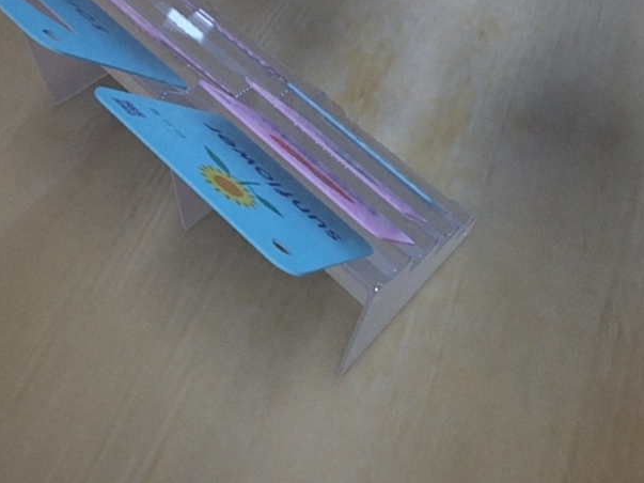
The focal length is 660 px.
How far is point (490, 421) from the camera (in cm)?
28.9
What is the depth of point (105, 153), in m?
0.331
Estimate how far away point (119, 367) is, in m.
0.278
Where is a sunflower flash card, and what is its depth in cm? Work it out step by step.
Position in the image: (191, 138)
Endpoints: (142, 96), (335, 265)
Size in pixels = sqrt((335 - 142)^2 + (265 - 96)^2) = 257 px
True size: about 8.1 cm
Distance = focal length * true size / size in pixels = 660 * 8.1 / 257 = 20.8 cm
